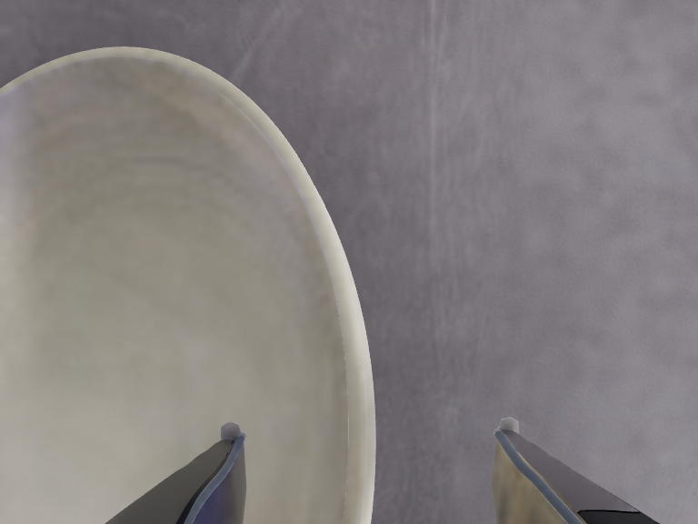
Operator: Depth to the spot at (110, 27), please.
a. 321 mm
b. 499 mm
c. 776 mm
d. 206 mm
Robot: a
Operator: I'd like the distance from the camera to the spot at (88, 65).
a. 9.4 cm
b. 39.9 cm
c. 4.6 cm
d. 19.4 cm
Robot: d
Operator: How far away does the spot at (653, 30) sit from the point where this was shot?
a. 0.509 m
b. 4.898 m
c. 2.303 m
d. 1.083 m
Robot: a
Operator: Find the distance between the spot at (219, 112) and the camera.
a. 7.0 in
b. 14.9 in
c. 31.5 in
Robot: a
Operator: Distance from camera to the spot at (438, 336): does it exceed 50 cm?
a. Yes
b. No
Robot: b
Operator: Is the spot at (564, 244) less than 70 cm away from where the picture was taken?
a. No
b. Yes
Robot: b
